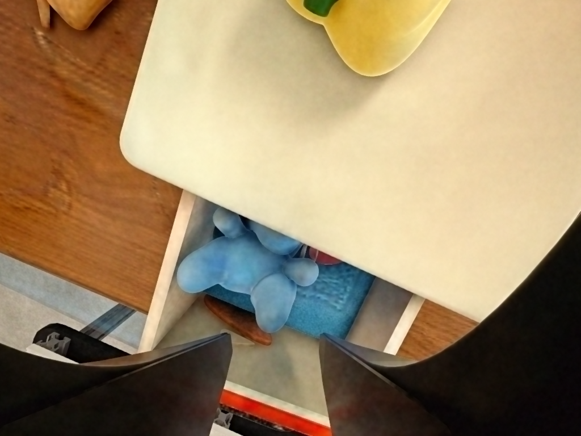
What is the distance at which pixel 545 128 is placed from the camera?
0.074m

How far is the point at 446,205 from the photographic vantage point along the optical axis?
8.0 centimetres

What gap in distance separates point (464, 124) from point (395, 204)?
0.102 ft

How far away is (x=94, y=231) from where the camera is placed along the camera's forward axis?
0.655 feet

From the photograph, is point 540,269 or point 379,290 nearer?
point 540,269

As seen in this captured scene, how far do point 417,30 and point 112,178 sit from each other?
21.5 cm

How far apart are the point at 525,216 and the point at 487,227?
0.038ft

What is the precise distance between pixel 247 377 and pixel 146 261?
0.132 metres

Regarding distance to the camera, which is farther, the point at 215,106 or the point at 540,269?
the point at 215,106

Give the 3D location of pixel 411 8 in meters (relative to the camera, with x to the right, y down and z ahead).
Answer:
(0.021, -0.037, 0.044)

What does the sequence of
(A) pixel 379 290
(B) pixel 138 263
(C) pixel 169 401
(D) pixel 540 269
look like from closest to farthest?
(D) pixel 540 269
(C) pixel 169 401
(A) pixel 379 290
(B) pixel 138 263

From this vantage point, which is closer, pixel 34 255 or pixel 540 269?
pixel 540 269

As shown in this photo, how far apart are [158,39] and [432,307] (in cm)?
22.9

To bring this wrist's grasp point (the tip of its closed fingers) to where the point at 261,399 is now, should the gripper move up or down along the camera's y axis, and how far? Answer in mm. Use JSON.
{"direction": "down", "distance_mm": 32}

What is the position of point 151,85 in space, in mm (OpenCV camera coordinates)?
(-45, -43, 79)

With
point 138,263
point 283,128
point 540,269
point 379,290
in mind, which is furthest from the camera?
point 138,263

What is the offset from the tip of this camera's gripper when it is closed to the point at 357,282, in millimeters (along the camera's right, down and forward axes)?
(46, -17, 35)

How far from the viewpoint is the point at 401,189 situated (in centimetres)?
8.0

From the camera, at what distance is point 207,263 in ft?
0.343

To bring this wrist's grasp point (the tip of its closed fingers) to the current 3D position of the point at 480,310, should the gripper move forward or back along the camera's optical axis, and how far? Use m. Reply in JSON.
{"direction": "back", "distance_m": 0.024}

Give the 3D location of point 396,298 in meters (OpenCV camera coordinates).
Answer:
(0.050, 0.038, 0.116)

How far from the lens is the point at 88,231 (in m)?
0.200

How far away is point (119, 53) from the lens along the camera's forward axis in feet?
0.570

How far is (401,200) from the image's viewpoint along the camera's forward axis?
8.1cm

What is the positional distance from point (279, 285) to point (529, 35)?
11.4 cm

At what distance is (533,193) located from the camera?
7.8 centimetres

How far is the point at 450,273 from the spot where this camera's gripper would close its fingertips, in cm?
7.6
